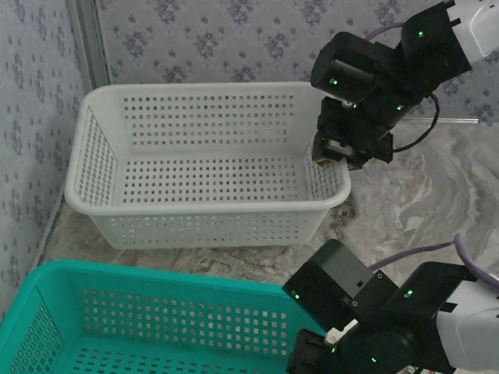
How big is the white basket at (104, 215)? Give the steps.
Physical size ≈ 35.3 cm
Opposite edges: (68, 167), (346, 163)
Size in pixels = √((346 − 68)² + (167 − 163)²) = 278 px
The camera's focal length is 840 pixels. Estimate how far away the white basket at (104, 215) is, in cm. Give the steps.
Depth = focal length × physical size ÷ size in pixels = 840 × 35.3 ÷ 278 = 106.7 cm
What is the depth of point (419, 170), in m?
1.28
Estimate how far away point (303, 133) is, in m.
1.24
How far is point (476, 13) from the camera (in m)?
0.91
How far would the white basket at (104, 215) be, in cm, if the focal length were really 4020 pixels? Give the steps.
Depth = focal length × physical size ÷ size in pixels = 4020 × 35.3 ÷ 278 = 510.5 cm
